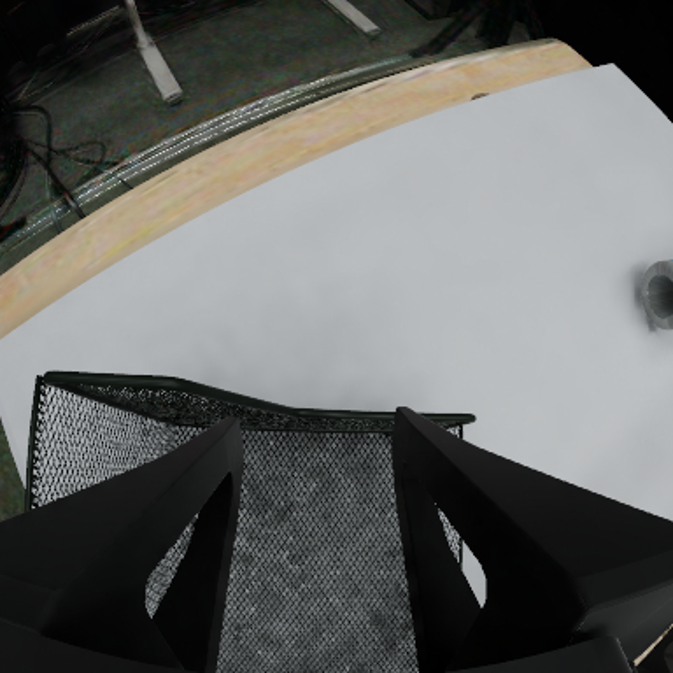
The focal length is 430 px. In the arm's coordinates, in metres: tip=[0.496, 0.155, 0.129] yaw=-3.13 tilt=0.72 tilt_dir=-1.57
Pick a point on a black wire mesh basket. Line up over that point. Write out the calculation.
Black wire mesh basket: pixel (247, 403)
Going straight down, the gripper lands at: (317, 451)
Offset right in the image ≈ -0.024 m
Offset up in the image ≈ 0.012 m
Image right, in the arm's axes = (cos(yaw), sin(yaw)) = (cos(-3.13), sin(-3.13)) = (-1.000, -0.012)
Image up, in the arm's axes = (-sin(yaw), cos(yaw)) = (0.012, -1.000)
Move = offset right · image right + offset up · image up = -0.024 · (-1.000, -0.012) + 0.012 · (0.012, -1.000) = (0.024, -0.012) m
Goal = tip + move = (0.496, 0.155) + (0.024, -0.012) = (0.520, 0.143) m
Distance to move = √(0.024² + (-0.012)²) = 0.027 m
Lined up before moving (within 0.02 m)? 0.027 ≥ 0.02, so no
